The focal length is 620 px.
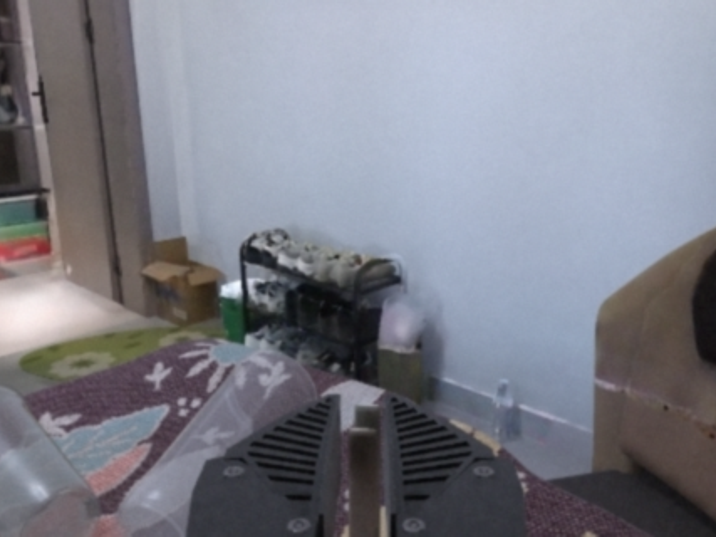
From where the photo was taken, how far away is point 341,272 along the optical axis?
2.007m

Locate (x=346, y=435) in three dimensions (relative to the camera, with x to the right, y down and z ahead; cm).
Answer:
(-1.0, 14.5, 53.9)

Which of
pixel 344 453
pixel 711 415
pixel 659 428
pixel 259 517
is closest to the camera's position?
pixel 259 517

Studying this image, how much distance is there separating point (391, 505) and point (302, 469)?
2.5 centimetres

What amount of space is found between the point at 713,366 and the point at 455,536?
34.55 inches

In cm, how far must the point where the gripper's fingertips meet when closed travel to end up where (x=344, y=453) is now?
35.4

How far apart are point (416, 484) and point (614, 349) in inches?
37.00

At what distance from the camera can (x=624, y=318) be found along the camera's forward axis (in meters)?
0.969

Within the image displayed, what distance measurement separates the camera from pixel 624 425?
95.4 centimetres

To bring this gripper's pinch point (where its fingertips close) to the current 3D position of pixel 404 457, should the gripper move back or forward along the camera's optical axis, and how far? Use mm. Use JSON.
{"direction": "back", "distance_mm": 38}

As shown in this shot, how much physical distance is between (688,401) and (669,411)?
0.032 m

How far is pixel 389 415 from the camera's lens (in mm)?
172

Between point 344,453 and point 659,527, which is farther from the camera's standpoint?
point 659,527

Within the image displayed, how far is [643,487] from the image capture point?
951 millimetres

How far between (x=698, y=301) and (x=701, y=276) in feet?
0.132

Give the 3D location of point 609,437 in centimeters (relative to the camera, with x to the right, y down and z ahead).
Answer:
(41.1, 27.5, 100.6)

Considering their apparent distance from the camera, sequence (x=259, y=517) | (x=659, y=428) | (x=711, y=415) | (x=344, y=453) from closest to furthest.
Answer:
(x=259, y=517) → (x=344, y=453) → (x=711, y=415) → (x=659, y=428)

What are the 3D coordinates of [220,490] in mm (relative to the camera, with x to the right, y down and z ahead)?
(-29, 48, 134)

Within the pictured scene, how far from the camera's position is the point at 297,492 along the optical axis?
0.436 feet

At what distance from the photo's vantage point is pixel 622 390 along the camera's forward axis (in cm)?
98.2

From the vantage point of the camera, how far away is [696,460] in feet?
2.786

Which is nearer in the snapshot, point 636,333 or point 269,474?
point 269,474

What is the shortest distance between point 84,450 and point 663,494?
0.821 m

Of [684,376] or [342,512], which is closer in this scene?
[342,512]

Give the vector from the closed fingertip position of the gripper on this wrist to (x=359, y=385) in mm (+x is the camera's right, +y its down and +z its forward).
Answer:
(0, 61, 409)

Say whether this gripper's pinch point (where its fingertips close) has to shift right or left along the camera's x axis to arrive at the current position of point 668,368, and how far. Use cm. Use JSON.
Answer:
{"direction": "right", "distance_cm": 45.6}

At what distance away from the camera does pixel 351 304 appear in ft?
7.155
